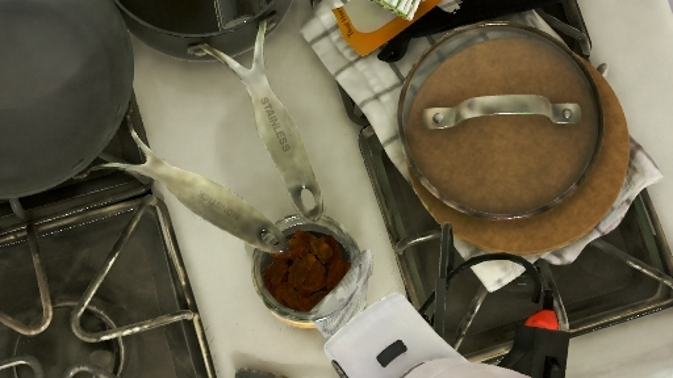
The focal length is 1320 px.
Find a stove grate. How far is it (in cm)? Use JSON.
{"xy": [90, 292], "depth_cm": 104.2}
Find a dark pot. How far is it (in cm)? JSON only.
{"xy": [178, 40], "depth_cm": 104.8}
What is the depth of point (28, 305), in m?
1.100
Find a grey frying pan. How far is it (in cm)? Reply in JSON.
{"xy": [55, 74], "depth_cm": 107.5}
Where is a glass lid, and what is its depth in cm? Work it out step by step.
Pixel: (490, 122)
Endpoints: (428, 48), (573, 192)
Size in the image = sqrt((573 - 428)**2 + (192 - 48)**2) = 204 px
Real size ~ 16.4 cm
Distance from the camera = focal length * real size / size in the image = 1320 * 16.4 / 204 = 106.1 cm
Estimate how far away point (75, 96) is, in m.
1.071
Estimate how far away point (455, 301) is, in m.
1.104
